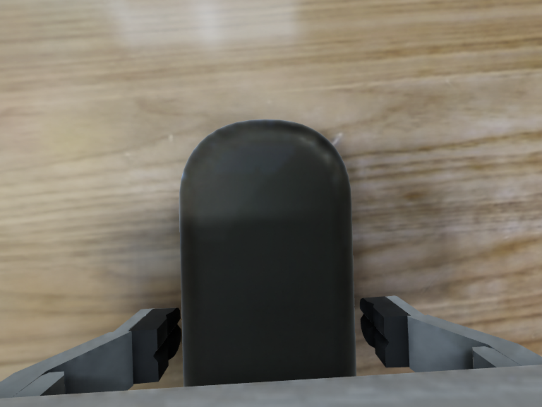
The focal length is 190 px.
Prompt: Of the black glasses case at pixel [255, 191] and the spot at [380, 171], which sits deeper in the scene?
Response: The spot at [380, 171] sits farther back.

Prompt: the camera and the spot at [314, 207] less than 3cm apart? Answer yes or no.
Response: no

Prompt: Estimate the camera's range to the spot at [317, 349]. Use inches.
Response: It's about 2.5in away.

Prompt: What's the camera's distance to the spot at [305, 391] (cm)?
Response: The depth is 3.2cm.

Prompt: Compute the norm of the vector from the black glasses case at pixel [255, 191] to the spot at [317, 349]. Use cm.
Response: Just about 5.5cm.

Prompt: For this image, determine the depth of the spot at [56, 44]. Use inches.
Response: Approximately 3.7in.

